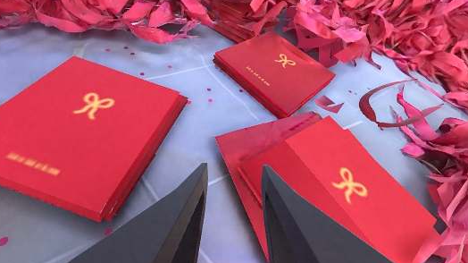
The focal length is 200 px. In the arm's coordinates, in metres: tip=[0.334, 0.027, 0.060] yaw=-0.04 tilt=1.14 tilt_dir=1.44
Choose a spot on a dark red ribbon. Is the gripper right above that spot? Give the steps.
Dark red ribbon: pixel (368, 112)
Spot straight below the gripper: (211, 212)
Gap right in the image ≈ 0.227 m
Gap up in the image ≈ 0.160 m
Image right, in the arm's axes = (cos(yaw), sin(yaw)) = (cos(-0.04), sin(-0.04)) = (0.999, -0.040)
Image up, in the arm's axes = (-sin(yaw), cos(yaw)) = (0.040, 0.999)
Move = gap right × image right + gap up × image up = 0.227 × (0.999, -0.040) + 0.160 × (0.040, 0.999) = (0.233, 0.151) m
Goal = tip + move = (0.334, 0.027) + (0.233, 0.151) = (0.567, 0.178) m
Distance to move = √(0.233² + 0.151²) = 0.278 m
Lined up (within 0.02 m)? 0.278 ≥ 0.02, so no
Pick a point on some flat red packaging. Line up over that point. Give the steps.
Flat red packaging: pixel (94, 121)
Spot straight below the gripper: (211, 212)
Gap right in the image ≈ -0.122 m
Gap up in the image ≈ 0.067 m
Image right, in the arm's axes = (cos(yaw), sin(yaw)) = (cos(-0.04), sin(-0.04)) = (0.999, -0.040)
Image up, in the arm's axes = (-sin(yaw), cos(yaw)) = (0.040, 0.999)
Move = gap right × image right + gap up × image up = -0.122 × (0.999, -0.040) + 0.067 × (0.040, 0.999) = (-0.119, 0.072) m
Goal = tip + move = (0.334, 0.027) + (-0.119, 0.072) = (0.215, 0.099) m
Distance to move = √((-0.119)² + 0.072²) = 0.139 m
Lined up already (within 0.02 m)? 0.139 ≥ 0.02, so no
